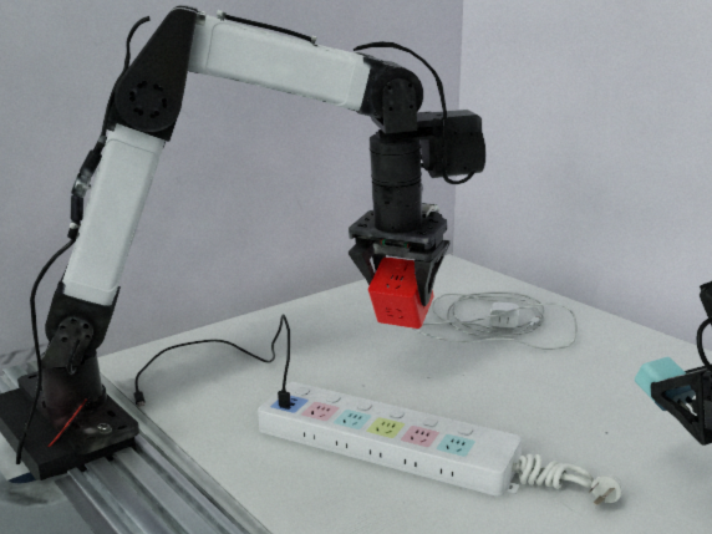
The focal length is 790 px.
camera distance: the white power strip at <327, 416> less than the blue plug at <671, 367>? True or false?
false
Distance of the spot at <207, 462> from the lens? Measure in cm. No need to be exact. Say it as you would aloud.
eighty-eight centimetres
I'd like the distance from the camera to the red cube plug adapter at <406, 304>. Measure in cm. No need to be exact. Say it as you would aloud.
ninety-three centimetres
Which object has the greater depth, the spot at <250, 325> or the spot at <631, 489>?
the spot at <250, 325>
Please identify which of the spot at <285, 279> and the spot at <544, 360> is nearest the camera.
the spot at <544, 360>
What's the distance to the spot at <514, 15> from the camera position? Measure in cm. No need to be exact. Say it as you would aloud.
one hundred thirty-one centimetres
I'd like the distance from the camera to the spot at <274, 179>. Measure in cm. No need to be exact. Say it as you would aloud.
one hundred twenty-four centimetres
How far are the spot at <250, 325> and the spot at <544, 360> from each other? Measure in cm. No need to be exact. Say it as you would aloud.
forty-five centimetres
